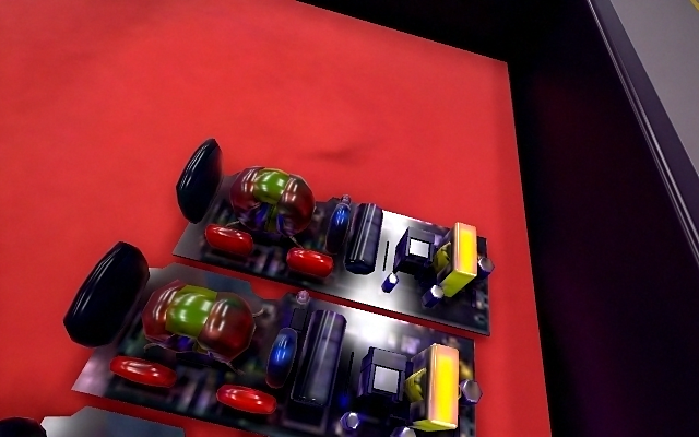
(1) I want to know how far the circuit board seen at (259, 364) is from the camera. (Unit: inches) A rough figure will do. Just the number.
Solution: 6
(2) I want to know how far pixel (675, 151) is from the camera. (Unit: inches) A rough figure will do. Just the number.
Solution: 7
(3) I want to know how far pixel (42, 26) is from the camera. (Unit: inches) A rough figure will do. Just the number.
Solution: 10
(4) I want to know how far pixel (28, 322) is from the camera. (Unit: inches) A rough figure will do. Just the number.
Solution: 6
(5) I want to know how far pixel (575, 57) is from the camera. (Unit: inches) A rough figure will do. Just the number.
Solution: 11
